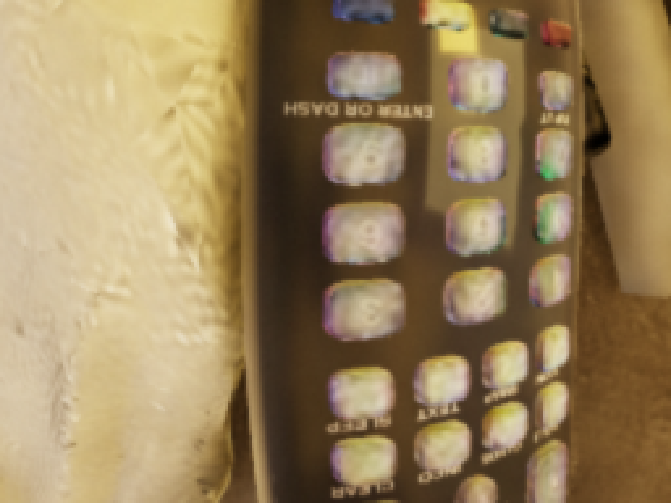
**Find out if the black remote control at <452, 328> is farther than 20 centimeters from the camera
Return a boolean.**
False

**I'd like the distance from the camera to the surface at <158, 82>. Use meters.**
0.074 meters

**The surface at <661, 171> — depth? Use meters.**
0.116 meters

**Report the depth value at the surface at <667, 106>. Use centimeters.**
11.5 centimeters

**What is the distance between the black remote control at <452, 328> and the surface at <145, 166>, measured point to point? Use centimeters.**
3.9 centimeters

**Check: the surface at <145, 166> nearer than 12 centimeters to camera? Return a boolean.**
True

